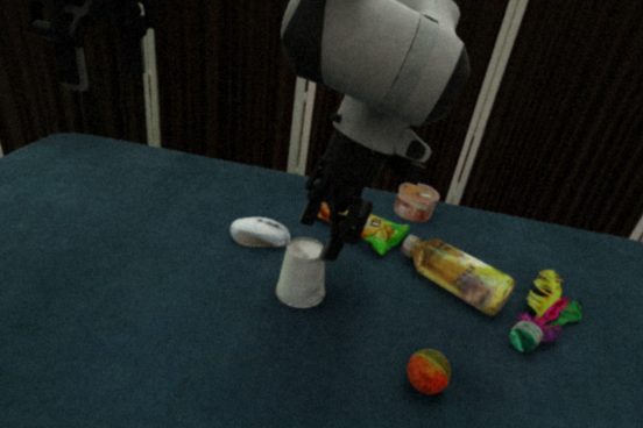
The length of the yellow drink bottle at pixel (429, 255) is about 17.5 cm.
The real-world width of the small orange green ball is close to 5.1 cm.
Comparing the yellow drink bottle at pixel (429, 255) and the small orange green ball, the more distant object is the yellow drink bottle.
A grasp on the yellow drink bottle at pixel (429, 255) requires a jaw opening of about 6.7 cm.
The straight-line distance between the white cup at pixel (298, 257) and the white computer mouse at pixel (253, 227) is 16.5 cm.
In this image, the depth of the white cup is roughly 57.6 cm.
